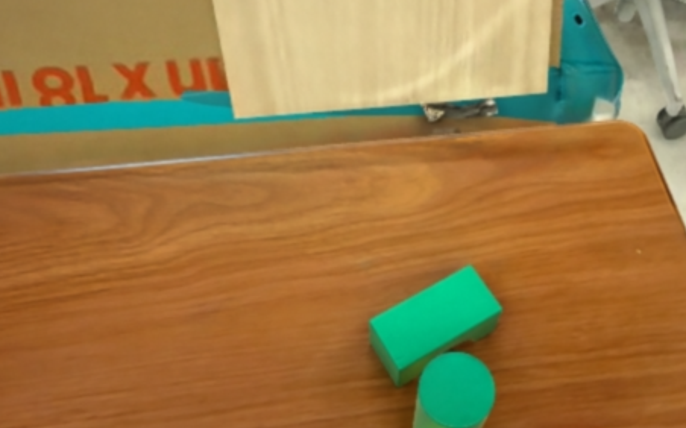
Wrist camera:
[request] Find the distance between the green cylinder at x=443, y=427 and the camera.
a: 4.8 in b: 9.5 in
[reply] b: 9.5 in
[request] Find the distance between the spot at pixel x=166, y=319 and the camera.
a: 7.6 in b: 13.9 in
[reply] b: 13.9 in
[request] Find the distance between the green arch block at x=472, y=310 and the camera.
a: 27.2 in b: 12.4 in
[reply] b: 12.4 in
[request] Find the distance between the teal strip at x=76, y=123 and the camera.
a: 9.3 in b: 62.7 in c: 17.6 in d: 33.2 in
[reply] c: 17.6 in
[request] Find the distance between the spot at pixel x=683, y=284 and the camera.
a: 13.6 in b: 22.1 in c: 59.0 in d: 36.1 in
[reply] a: 13.6 in
